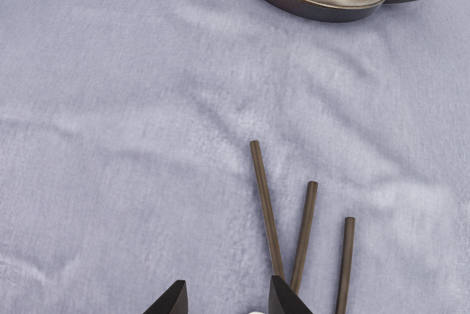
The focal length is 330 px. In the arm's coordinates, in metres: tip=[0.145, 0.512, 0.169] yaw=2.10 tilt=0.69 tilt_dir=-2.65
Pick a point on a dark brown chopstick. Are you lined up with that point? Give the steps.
Dark brown chopstick: at (255, 155)
Where the gripper would land, going straight down: (226, 279)
Gap right in the picture ≈ 0.018 m
Gap up in the picture ≈ 0.080 m
Picture right, in the arm's axes = (cos(yaw), sin(yaw)) = (cos(2.10), sin(2.10)) = (-0.505, 0.863)
Picture up, in the arm's axes = (-sin(yaw), cos(yaw)) = (-0.863, -0.505)
Move = gap right × picture right + gap up × picture up = 0.018 × (-0.505, 0.863) + 0.080 × (-0.863, -0.505) = (-0.078, -0.025) m
Target = tip + move = (0.145, 0.512) + (-0.078, -0.025) = (0.067, 0.487) m
Distance to move = √((-0.078)² + (-0.025)²) = 0.082 m
Lined up (within 0.02 m)? 0.082 ≥ 0.02, so no
